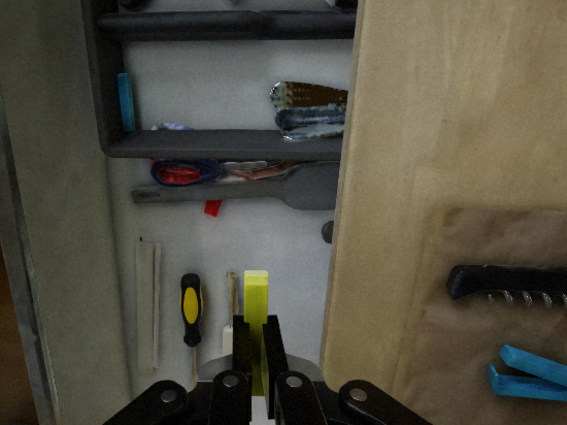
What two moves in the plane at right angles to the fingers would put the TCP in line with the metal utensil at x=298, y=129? Shift it 56 mm to the right and 62 mm up.
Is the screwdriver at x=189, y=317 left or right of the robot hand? That's left.
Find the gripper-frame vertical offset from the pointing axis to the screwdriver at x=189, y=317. The up/down offset of the screwdriver at x=189, y=317 from the tool axis, in the end effector's frame, is 159 mm down.
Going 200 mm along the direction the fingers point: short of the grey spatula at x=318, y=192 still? Yes.
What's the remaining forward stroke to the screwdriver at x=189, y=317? Around 262 mm to go.
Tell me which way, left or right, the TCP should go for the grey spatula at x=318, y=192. Right!
